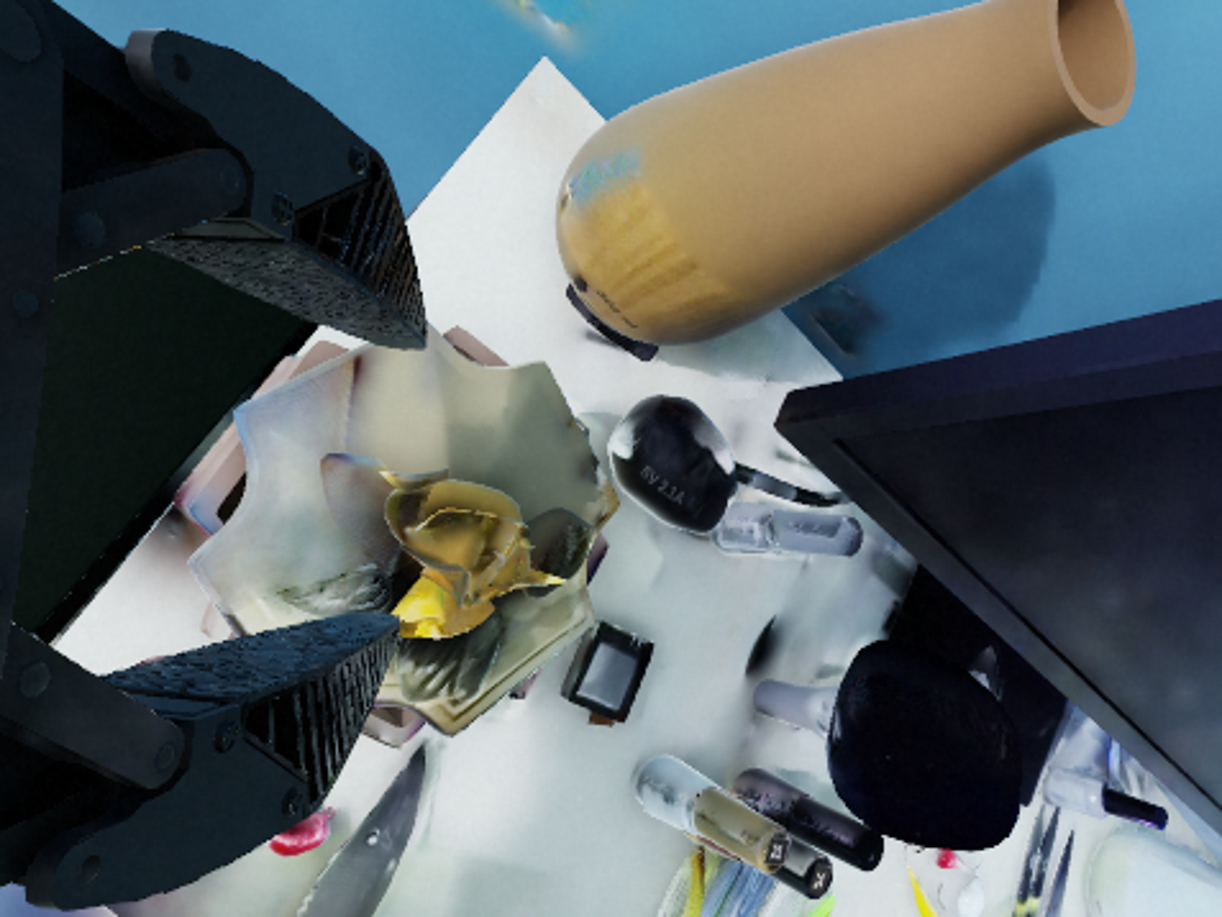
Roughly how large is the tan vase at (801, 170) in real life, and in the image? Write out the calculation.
Physical span ≈ 21.6 cm
Edges: (563, 266), (1133, 38)
Span in the image = √((1133 − 563)² + (266 − 38)²) = 614 px
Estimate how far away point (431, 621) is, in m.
0.242
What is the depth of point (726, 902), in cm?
41.5
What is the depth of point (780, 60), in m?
0.272
